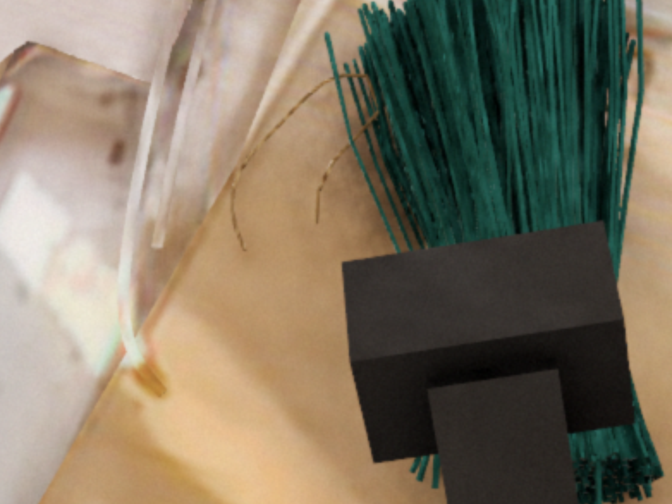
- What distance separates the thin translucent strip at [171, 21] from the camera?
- About 55.6 centimetres.
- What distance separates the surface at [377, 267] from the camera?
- About 34.6 centimetres.
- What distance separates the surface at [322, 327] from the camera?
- About 52.5 centimetres.
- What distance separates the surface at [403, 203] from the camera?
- About 52.7 centimetres.
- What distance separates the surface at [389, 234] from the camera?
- About 51.9 centimetres.
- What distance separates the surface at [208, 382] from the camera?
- About 51.8 centimetres.
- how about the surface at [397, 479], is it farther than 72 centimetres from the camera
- Nope
